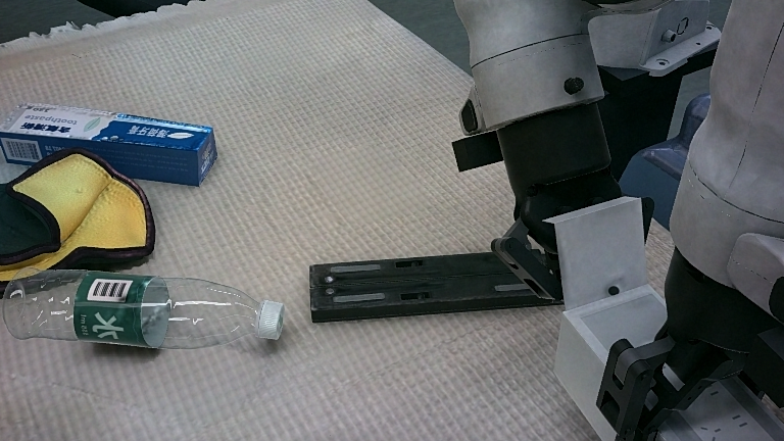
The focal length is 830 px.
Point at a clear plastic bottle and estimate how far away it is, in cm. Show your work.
Position in the image: (89, 313)
Edges: (131, 345), (135, 274)
Size in pixels = √((135 − 131)² + (345 − 274)²) = 71 px
True size ≈ 5.9 cm
Depth = focal length × true size ÷ size in pixels = 830 × 5.9 ÷ 71 = 69.0 cm
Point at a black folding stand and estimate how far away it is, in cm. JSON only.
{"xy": [409, 287], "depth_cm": 73.9}
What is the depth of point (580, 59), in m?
0.573
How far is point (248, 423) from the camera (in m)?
0.647
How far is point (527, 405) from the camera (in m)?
0.661
